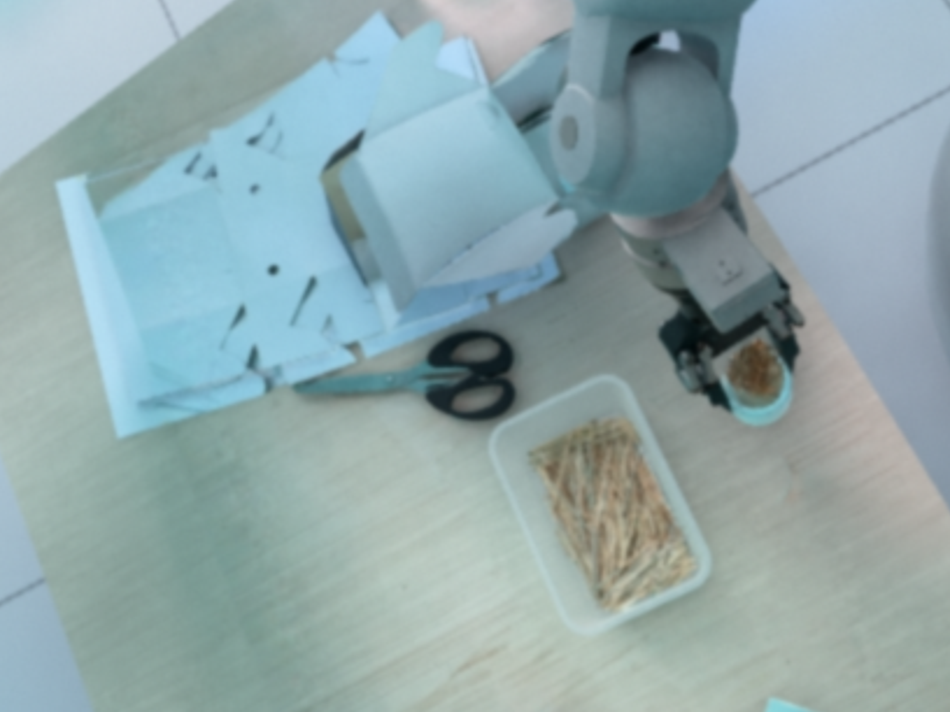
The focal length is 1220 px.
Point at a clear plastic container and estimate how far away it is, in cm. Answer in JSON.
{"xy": [590, 399], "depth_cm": 96.5}
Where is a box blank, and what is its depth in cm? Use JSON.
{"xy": [229, 250], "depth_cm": 110.8}
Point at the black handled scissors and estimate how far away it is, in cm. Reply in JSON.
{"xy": [436, 389], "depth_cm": 103.4}
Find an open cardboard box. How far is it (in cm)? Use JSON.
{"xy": [469, 161], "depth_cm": 98.6}
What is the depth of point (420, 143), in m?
0.99
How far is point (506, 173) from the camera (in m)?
0.98
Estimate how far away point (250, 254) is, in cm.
110.1
